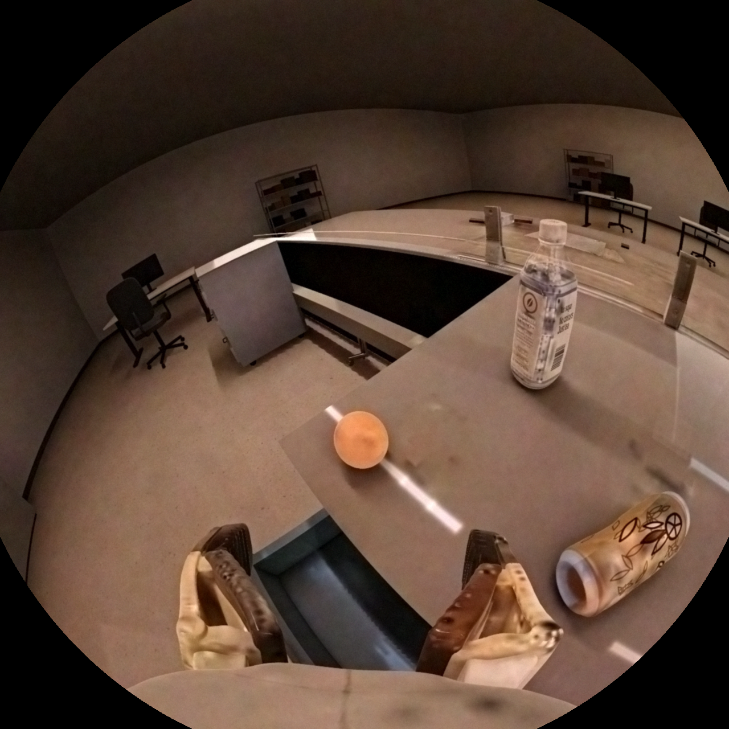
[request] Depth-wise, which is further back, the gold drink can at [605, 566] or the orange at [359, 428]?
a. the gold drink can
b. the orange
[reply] b
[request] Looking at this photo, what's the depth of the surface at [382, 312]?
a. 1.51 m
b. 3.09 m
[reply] a
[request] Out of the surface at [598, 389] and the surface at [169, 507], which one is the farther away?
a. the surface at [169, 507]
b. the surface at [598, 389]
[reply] a
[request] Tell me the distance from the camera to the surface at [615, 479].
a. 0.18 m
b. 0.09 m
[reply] a
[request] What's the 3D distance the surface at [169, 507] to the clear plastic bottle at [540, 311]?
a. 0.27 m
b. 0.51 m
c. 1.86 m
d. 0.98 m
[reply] c
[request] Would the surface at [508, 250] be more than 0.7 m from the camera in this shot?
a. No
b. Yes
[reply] b
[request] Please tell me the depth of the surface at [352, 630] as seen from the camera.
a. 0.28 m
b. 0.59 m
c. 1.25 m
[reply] a
